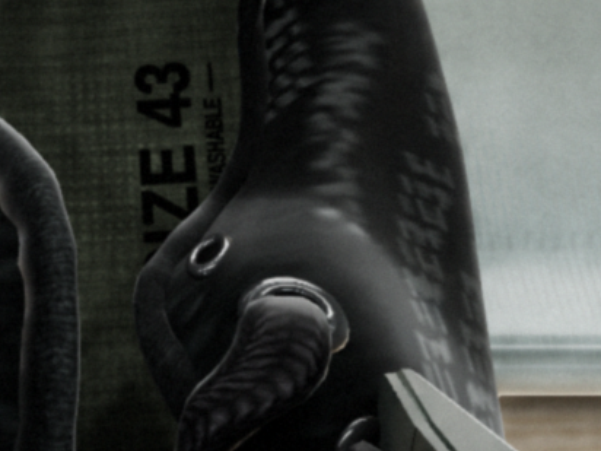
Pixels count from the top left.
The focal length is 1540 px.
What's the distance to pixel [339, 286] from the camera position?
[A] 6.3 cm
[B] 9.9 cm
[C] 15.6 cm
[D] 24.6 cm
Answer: C
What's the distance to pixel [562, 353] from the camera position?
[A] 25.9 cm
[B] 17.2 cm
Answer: A
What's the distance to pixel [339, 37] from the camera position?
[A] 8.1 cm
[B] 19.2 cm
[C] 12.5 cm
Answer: B
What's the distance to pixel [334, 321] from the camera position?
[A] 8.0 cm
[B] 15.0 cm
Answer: B
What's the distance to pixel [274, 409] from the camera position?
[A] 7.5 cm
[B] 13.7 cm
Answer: B
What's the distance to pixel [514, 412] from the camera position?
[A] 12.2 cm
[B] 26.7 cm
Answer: B
